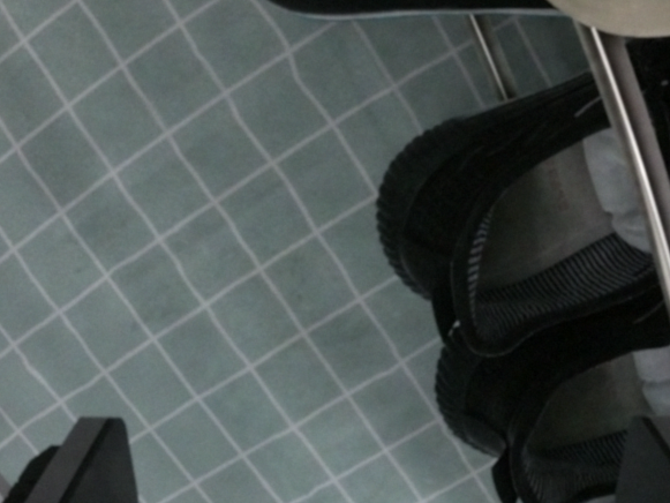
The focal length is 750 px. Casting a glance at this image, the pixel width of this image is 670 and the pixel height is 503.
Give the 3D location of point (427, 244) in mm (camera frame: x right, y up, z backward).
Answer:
(38, 3, -304)

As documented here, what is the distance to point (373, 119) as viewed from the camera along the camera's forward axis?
0.411m

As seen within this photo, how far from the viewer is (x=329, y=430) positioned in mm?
455

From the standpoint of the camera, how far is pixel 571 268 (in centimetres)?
32.4

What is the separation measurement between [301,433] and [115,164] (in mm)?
199

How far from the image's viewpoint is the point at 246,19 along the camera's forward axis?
0.395 m

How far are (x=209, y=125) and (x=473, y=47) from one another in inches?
6.00

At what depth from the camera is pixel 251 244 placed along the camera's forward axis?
1.399ft

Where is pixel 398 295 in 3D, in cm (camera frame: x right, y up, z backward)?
(3.7, -2.6, -43.5)

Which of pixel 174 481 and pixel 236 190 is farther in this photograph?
pixel 174 481

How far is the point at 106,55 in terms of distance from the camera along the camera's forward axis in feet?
1.306

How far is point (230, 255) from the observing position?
1.402ft

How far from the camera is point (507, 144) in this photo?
29.6 cm

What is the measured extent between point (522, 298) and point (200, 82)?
0.210 metres

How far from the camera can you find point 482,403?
0.323 metres

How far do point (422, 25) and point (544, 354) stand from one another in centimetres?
19.9

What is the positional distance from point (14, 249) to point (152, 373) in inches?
4.49

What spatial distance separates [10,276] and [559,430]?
326mm

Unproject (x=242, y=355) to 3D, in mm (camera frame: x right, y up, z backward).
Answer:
(-56, -62, -442)
